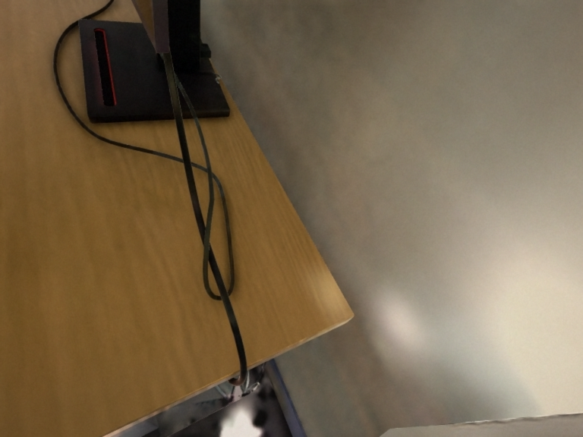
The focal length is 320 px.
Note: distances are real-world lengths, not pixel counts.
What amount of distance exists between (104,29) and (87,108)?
212 millimetres

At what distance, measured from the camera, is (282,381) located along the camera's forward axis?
3.186ft

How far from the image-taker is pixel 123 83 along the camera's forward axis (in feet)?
1.64

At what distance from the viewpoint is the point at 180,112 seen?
1.015ft

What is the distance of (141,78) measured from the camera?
517 mm

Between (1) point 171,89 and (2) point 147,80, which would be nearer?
(1) point 171,89

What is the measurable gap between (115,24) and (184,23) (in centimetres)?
18.3

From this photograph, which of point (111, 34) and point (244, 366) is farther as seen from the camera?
point (111, 34)

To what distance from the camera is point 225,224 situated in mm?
410

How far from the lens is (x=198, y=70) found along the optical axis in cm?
56.5

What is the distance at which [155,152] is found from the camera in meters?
0.41

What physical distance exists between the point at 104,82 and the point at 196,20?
0.560 feet

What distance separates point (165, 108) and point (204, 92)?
0.248ft

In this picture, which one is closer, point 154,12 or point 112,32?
point 154,12

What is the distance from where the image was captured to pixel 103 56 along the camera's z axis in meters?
0.53

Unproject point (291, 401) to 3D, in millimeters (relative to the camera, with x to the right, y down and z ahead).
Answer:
(1, 540, 947)

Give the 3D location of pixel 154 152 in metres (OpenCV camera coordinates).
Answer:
(-0.174, -0.084, 0.408)
